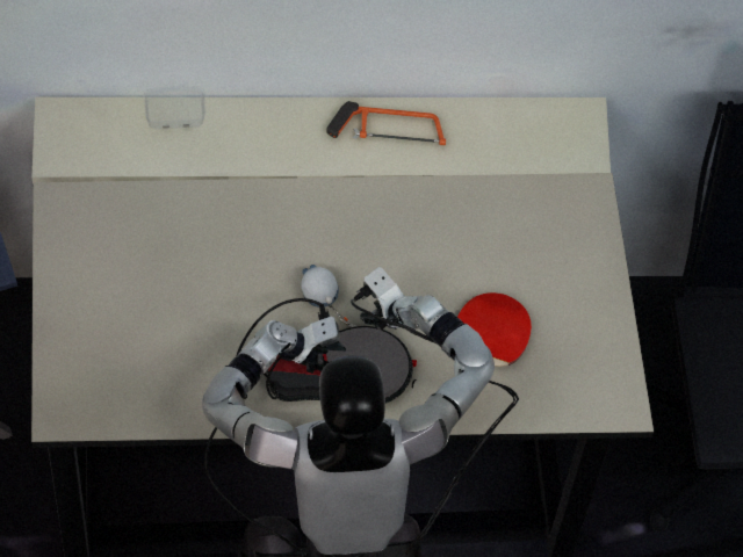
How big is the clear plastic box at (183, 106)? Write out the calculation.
Physical size ≈ 12.7 cm
Endpoints: (144, 108), (205, 106)
Size in the image = √((205 - 144)² + (108 - 106)²) = 61 px
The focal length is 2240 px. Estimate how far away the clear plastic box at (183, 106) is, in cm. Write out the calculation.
Distance from the camera = focal length × physical size / size in the image = 2240 × 12.7 / 61 = 466.4 cm
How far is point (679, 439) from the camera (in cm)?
522.5
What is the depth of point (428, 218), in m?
4.608
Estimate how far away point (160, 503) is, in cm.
506.7
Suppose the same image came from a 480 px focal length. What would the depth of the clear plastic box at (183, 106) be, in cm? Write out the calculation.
Distance from the camera = focal length × physical size / size in the image = 480 × 12.7 / 61 = 99.9 cm
